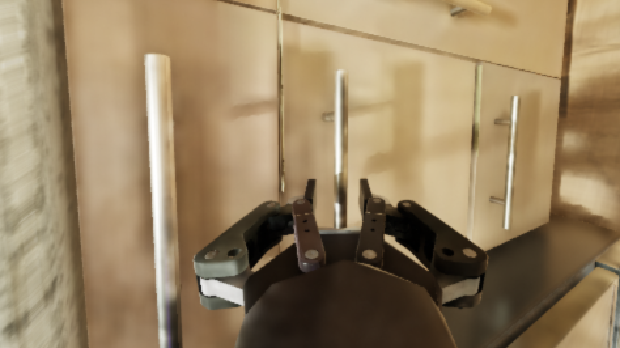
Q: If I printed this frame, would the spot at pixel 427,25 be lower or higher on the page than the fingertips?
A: higher
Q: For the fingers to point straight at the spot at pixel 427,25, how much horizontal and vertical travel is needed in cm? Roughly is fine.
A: right by 11 cm / up by 16 cm
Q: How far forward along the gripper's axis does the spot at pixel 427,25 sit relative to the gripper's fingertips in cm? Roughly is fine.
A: 12 cm
